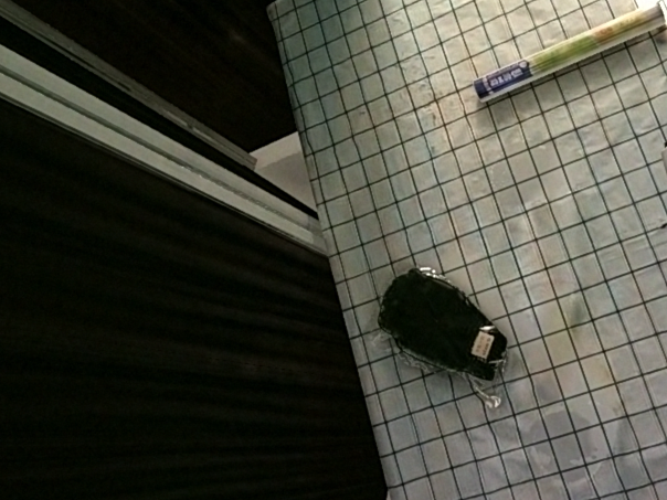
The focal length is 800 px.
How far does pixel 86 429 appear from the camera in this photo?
0.97m

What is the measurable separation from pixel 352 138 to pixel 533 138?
12.27 inches

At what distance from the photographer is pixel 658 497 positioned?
106.1cm

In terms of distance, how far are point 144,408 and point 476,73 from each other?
2.400 feet

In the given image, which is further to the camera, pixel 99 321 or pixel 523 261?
pixel 523 261

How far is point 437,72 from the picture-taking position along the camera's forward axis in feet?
4.36

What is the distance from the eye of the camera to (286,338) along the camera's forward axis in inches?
54.35

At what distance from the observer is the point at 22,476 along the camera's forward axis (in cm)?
88.6

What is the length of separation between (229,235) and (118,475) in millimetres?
365

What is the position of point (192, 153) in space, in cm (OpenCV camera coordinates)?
(-18.8, -13.0, 109.6)

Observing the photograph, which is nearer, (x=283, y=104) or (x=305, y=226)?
(x=305, y=226)

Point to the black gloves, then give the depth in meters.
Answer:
(470, 342), 1.190 meters

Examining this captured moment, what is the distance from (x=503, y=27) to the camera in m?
1.30

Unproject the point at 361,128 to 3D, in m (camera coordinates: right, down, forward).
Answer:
(0.050, -0.208, 1.368)

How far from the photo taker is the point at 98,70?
5.682ft

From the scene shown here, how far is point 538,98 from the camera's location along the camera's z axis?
124.7 cm

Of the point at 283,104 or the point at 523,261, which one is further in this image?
the point at 283,104

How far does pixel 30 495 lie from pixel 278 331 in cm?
53.1
